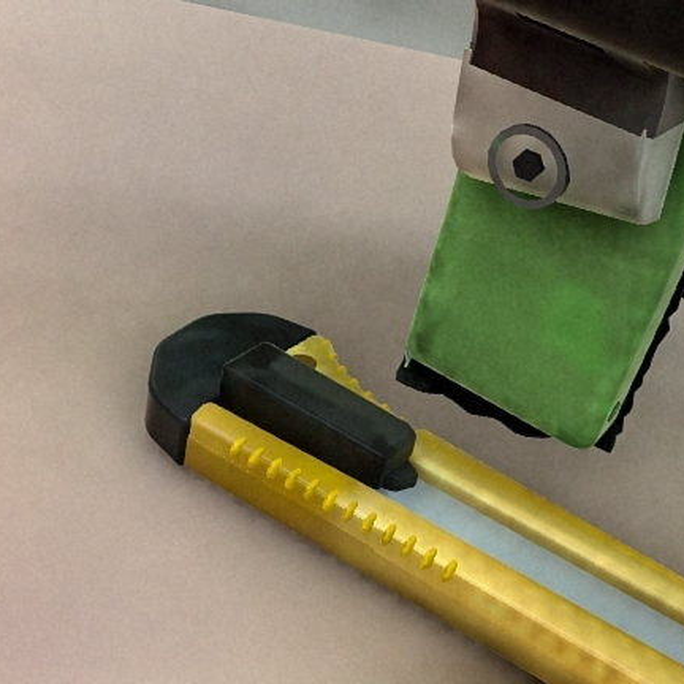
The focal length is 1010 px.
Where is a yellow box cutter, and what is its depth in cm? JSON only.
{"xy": [368, 512], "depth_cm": 15.3}
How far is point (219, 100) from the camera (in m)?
0.297
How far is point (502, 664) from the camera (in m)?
0.149
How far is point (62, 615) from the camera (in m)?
0.140
